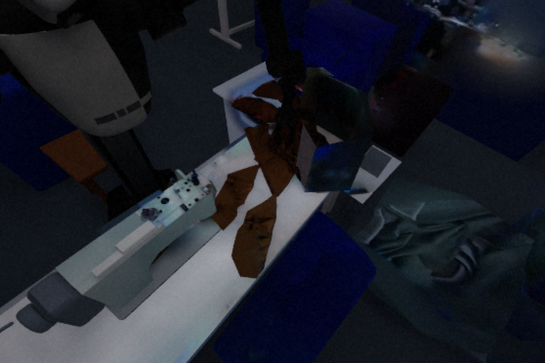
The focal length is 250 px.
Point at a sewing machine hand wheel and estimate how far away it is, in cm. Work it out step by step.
Position in the image: (30, 322)
Edge pixels: (21, 309), (47, 330)
Size in the image = sqrt((47 - 21)^2 + (330 - 309)^2) = 33 px
True size: about 7.4 cm
Depth = focal length * true size / size in the image = 250 * 7.4 / 33 = 56.1 cm
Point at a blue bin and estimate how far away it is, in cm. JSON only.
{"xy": [317, 257], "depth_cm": 106.9}
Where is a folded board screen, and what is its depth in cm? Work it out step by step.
Position in the image: (355, 127)
Edge pixels: (332, 191), (339, 81)
Size in the image = sqrt((339 - 332)^2 + (191 - 81)^2) = 110 px
True size: about 49.9 cm
Depth = focal length * true size / size in the image = 250 * 49.9 / 110 = 113.4 cm
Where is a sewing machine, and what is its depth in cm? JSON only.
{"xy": [81, 302], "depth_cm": 61.9}
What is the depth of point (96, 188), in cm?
142.7
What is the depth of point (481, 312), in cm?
130.5
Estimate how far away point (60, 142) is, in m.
1.419
